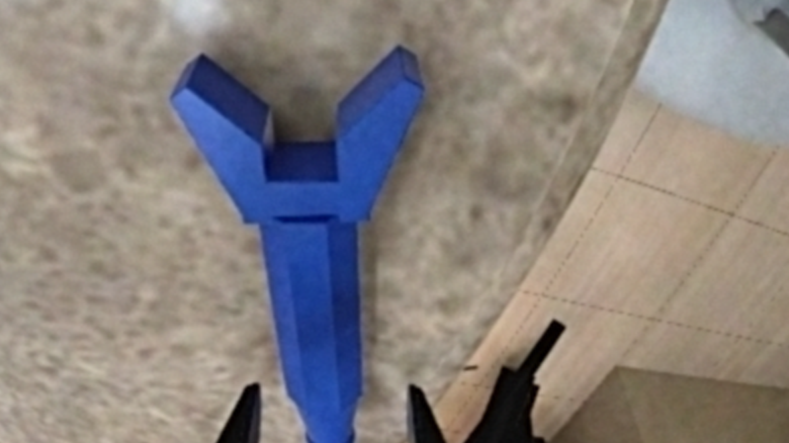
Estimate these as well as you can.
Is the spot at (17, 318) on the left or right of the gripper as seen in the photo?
Left, I think.
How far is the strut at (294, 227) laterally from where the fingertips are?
0.6 centimetres left, roughly.
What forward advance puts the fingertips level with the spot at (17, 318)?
Looks like 2.5 centimetres.
